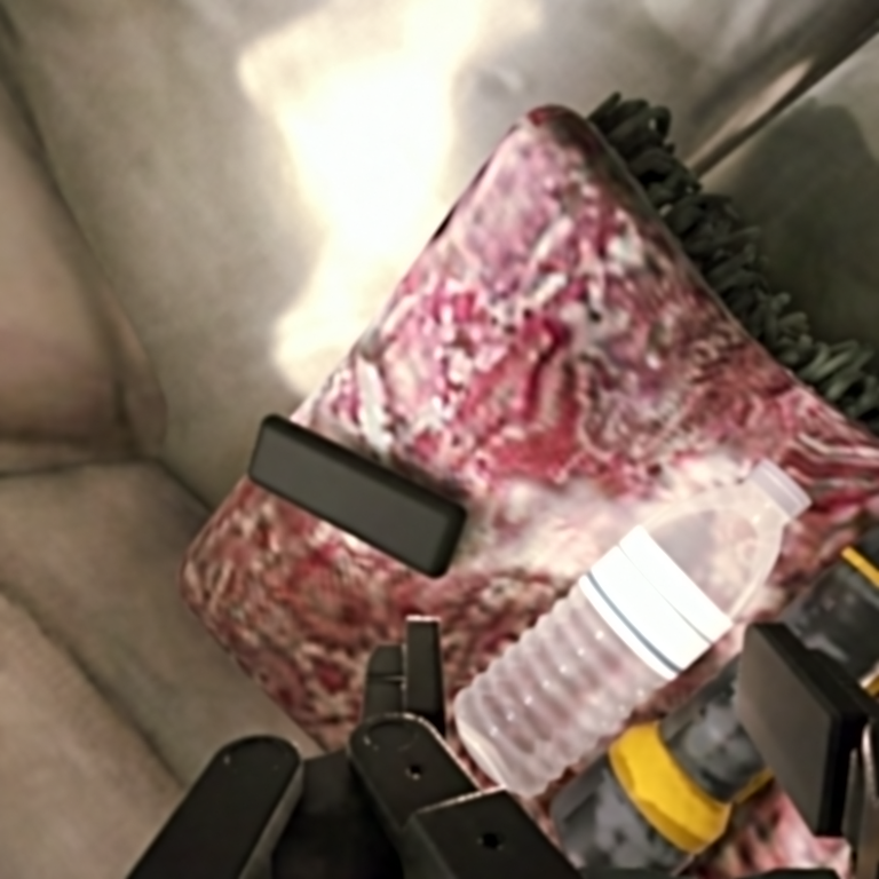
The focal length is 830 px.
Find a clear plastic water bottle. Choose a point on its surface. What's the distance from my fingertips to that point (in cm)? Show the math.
Where the fingertips would meet: at (585, 653), depth ≈ 16.7 cm
Clear plastic water bottle: at (690, 579), depth ≈ 36.6 cm
Forward = object depth − fingertip depth = 36.6 − 16.7 = 19.9 cm
Right of the fingertips ≈ 8.2 cm
Down from the fingertips ≈ 1.9 cm
Straight-line distance = √(forward² + right² + down²) = √(19.9² + 8.2² + 1.9²) = 21.6 cm
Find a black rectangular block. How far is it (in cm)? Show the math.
Pixel: (339, 470)
Edge pixels: (338, 529), (373, 460)
Span in pixels = √((373 − 338)² + (529 − 460)²) = 77 px
Physical span ≈ 3.9 cm
Distance from the camera = focal length × physical span / span in pixels = 830 × 3.9 / 77 = 42.0 cm
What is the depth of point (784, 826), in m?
0.384
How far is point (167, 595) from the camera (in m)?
0.544
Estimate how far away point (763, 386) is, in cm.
39.7
